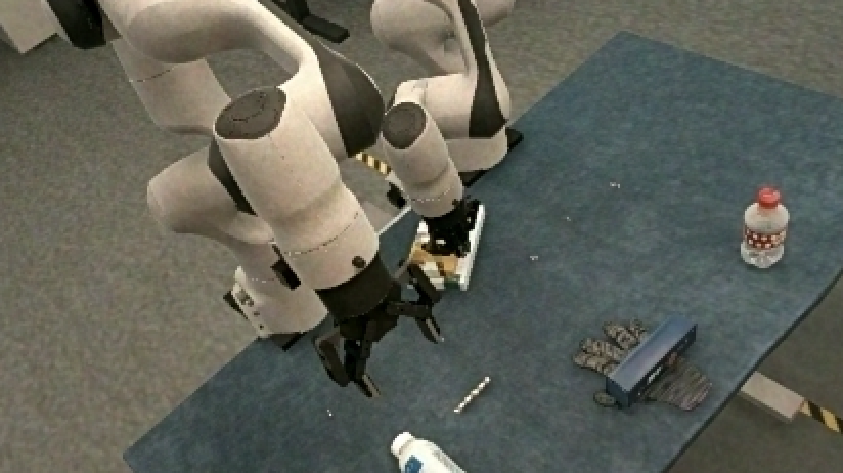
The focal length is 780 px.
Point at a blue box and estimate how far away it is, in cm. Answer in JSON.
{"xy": [645, 371], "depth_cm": 116.8}
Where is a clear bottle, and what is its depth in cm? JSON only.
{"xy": [756, 248], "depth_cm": 125.6}
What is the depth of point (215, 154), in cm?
74.5
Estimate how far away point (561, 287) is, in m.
1.372
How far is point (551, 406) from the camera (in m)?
1.234
